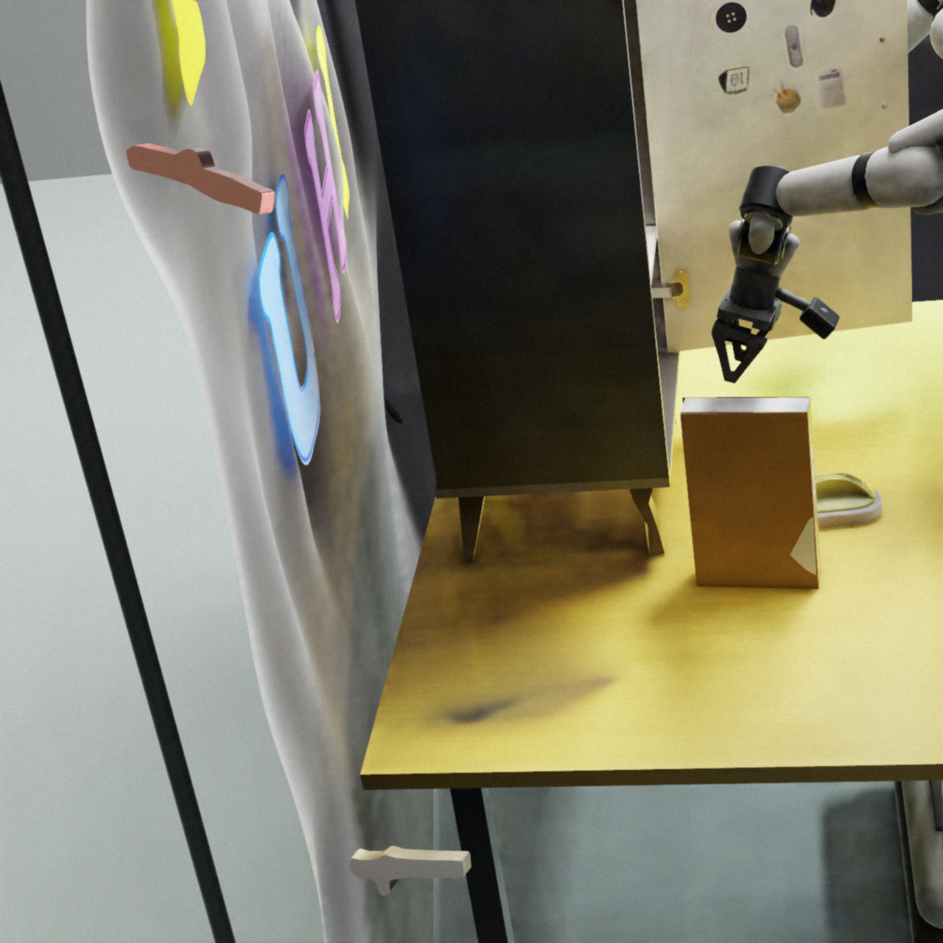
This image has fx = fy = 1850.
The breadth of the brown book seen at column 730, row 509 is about 0.16 m.
